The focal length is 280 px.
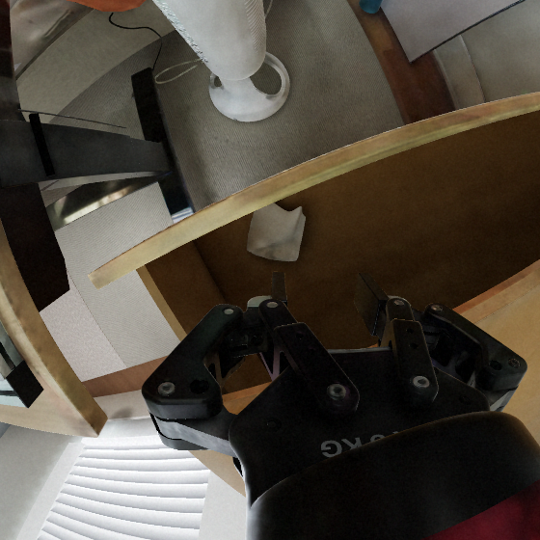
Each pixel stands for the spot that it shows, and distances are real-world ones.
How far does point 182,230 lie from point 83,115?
1034 millimetres

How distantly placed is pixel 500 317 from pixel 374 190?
0.803ft

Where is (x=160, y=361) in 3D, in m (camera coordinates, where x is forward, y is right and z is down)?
(1.161, -0.495, 0.411)

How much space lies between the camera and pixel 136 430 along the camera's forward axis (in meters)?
0.973

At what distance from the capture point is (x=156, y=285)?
255mm

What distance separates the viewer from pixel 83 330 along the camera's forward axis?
112.0 cm

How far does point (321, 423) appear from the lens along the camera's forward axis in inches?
2.56

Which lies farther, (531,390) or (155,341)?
(155,341)

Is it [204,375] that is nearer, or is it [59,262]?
[204,375]

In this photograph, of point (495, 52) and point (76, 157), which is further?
point (495, 52)

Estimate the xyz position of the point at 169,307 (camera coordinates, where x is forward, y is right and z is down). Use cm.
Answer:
(26.2, -9.9, 3.6)

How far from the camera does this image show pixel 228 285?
1.380 feet

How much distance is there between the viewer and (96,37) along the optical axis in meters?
0.427

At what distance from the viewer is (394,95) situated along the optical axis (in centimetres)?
75.4

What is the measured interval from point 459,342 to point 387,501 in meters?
0.097

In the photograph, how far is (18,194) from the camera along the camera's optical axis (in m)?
0.224

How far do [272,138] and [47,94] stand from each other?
0.725 metres

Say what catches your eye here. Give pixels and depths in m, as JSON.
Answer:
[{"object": "white tissue", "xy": [283, 234], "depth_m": 0.360}]
